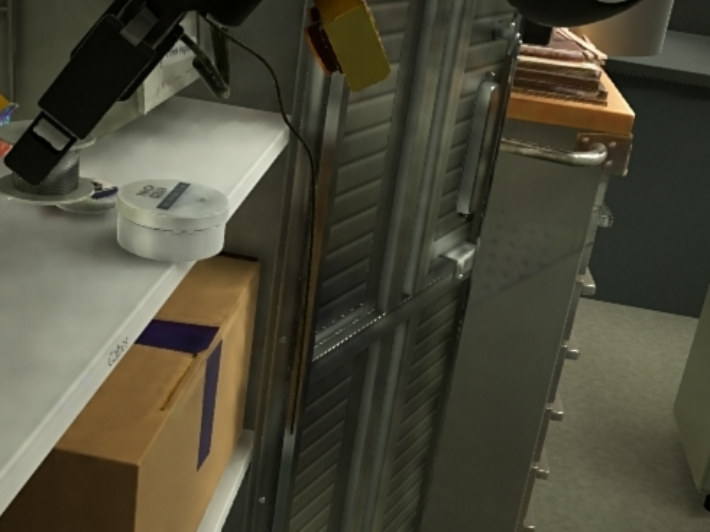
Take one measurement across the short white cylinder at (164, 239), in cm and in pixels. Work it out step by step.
Physical size ≈ 5.9 cm
Edge pixels: (117, 236), (222, 243)
Apparent size = √((222 - 117)² + (243 - 236)²) = 105 px
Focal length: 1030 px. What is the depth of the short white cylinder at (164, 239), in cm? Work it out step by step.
Depth = focal length × physical size / apparent size = 1030 × 5.9 / 105 = 57.9 cm
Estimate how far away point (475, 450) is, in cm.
154.9
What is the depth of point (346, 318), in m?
1.029
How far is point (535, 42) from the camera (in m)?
1.415
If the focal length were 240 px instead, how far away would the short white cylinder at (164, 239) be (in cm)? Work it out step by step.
Depth = focal length × physical size / apparent size = 240 × 5.9 / 105 = 13.5 cm
